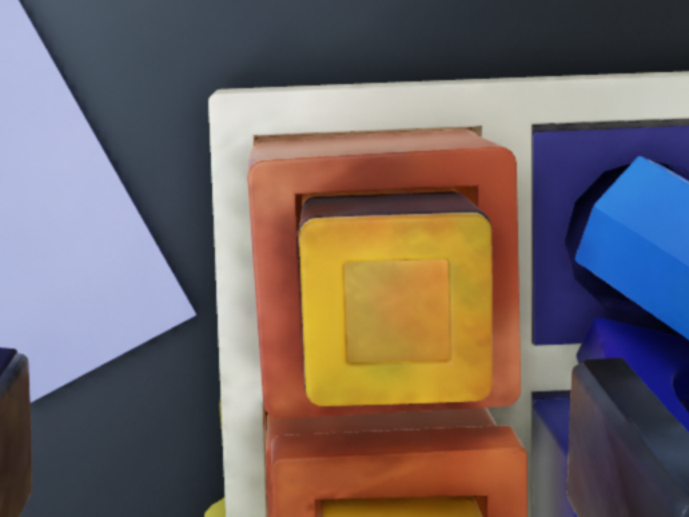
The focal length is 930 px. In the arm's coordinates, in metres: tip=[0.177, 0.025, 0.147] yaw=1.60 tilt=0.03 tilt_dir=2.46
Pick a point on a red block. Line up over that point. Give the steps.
Red block: pixel (486, 456)
Going straight down, the gripper lands at: (294, 297)
Offset right in the picture ≈ 0.041 m
Offset up in the picture ≈ -0.035 m
Picture right, in the arm's axes = (cos(yaw), sin(yaw)) = (cos(1.60), sin(1.60)) = (-0.029, 1.000)
Picture up, in the arm's axes = (-sin(yaw), cos(yaw)) = (-1.000, -0.029)
Move = offset right · picture right + offset up · picture up = 0.041 · (-0.029, 1.000) + (-0.035) · (-1.000, -0.029) = (0.034, 0.042) m
Goal = tip + move = (0.177, 0.025) + (0.034, 0.042) = (0.211, 0.067) m
Distance to move = √(0.034² + 0.042²) = 0.054 m
Lined up to begin with (within 0.02 m)? 0.054 ≥ 0.02, so no
